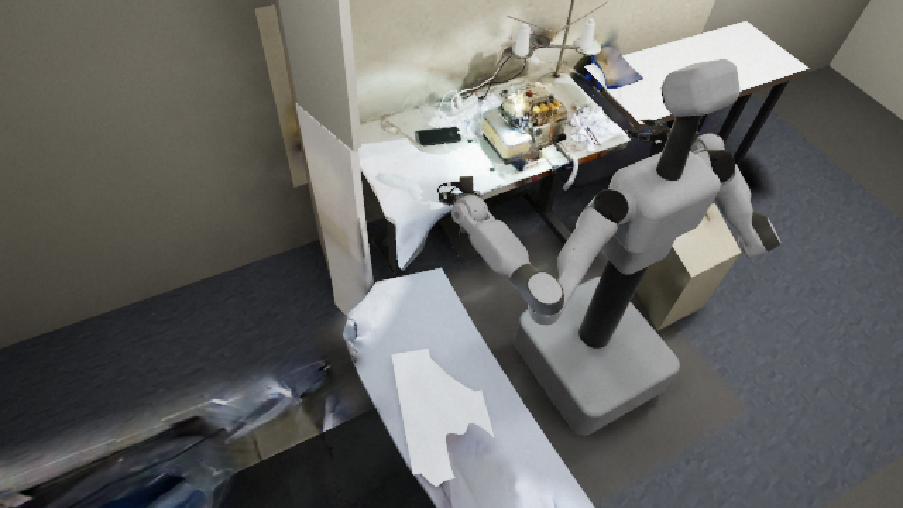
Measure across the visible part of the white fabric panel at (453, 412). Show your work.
Real size ≈ 26.1 cm
Edges: (403, 422), (486, 407)
Size in the image = √((486 - 403)² + (422 - 407)²) = 84 px
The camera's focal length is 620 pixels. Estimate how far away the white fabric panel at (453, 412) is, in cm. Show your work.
Depth = focal length × real size / size in the image = 620 × 26.1 / 84 = 192.6 cm
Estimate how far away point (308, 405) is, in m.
2.526
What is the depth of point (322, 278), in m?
2.902
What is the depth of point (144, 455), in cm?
237.3
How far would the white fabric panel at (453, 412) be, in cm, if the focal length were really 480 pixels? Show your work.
Depth = focal length × real size / size in the image = 480 × 26.1 / 84 = 149.1 cm
